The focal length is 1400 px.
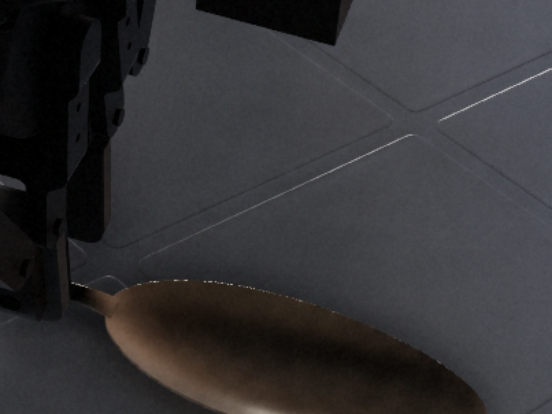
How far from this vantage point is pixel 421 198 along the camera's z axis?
439mm

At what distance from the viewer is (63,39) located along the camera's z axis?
0.298 m

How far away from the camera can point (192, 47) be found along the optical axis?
0.474 metres

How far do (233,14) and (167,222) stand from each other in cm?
18.9

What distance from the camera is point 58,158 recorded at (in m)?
0.320

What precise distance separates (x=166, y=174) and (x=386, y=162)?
70mm

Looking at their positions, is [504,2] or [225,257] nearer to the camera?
[225,257]

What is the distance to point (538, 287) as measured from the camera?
0.420 m

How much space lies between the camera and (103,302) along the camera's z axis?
39.0cm

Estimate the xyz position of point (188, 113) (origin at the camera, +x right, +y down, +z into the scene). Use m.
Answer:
(-0.028, -0.030, 0.454)

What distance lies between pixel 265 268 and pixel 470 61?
11.9 cm

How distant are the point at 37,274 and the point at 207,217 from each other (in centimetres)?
8.0

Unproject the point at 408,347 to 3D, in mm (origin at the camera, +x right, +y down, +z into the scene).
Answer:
(37, 39, 391)

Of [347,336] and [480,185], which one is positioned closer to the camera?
[347,336]

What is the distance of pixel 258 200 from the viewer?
43.3cm

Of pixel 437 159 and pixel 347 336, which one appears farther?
pixel 437 159

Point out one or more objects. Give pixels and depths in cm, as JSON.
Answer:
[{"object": "metal spoon", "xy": [400, 390], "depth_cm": 38.6}]

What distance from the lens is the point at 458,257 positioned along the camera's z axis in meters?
0.425
